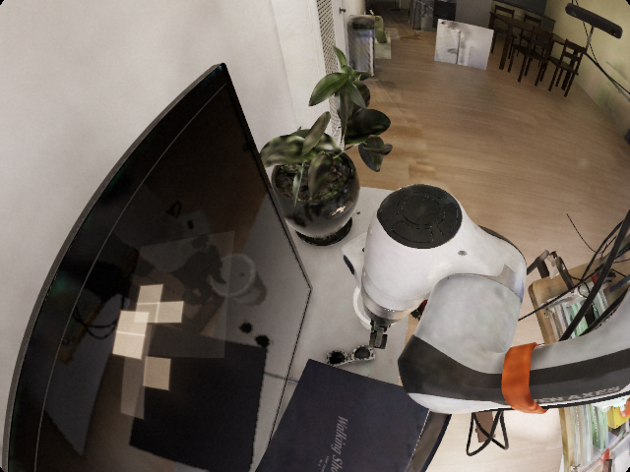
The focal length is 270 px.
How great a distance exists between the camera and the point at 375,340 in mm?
392

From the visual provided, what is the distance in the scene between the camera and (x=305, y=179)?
0.671 m

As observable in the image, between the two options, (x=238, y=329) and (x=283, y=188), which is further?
(x=283, y=188)

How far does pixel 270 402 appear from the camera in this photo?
470 mm

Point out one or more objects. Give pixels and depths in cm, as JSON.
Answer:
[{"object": "sunglasses", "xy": [357, 352], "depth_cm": 61.1}, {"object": "plant", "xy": [323, 202], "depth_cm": 59.8}, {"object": "black television", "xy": [153, 345], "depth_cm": 18.3}]

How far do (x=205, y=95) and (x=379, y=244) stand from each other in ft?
0.665

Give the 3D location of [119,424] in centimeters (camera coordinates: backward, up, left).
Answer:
(-13.5, -14.9, 15.4)

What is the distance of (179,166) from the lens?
0.653 ft

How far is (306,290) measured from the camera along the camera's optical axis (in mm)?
644

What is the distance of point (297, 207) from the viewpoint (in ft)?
2.005

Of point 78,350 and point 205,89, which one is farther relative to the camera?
point 205,89

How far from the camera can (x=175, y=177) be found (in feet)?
0.646

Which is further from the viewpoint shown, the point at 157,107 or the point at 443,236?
the point at 157,107

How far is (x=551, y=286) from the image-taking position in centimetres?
52.0

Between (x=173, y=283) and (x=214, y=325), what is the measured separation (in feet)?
0.292

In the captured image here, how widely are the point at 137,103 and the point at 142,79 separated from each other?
0.048 metres

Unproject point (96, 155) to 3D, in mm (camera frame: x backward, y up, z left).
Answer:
(-302, 122, 331)

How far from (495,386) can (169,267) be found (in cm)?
26.0
